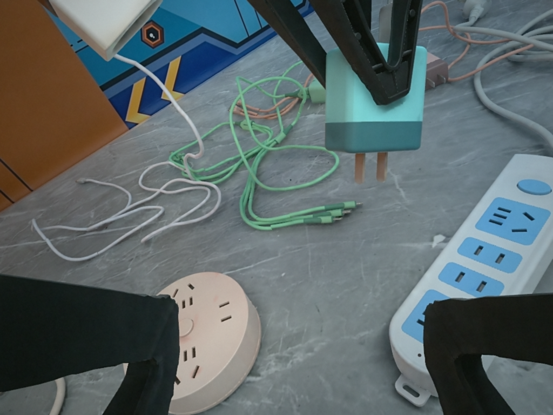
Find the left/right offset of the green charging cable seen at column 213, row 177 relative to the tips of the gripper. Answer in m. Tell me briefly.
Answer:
Should be 0.083 m to the left.
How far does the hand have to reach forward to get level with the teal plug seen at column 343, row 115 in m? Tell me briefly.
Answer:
Roughly 0.077 m ahead of the tips.
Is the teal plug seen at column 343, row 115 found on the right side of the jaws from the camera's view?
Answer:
Yes.
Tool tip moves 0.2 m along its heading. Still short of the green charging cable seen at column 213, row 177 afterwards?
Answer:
Yes.
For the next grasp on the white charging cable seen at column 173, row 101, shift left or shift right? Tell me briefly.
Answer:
Left, judging by the image.
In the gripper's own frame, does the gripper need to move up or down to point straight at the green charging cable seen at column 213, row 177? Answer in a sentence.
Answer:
The gripper should go up.
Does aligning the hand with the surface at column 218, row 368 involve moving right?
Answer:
No.
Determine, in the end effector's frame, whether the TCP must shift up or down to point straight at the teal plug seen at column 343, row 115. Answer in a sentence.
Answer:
Shift up.
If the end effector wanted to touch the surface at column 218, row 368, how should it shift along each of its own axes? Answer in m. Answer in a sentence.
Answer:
It's 0.043 m to the left, 0.086 m down and 0.143 m forward in the gripper's frame.
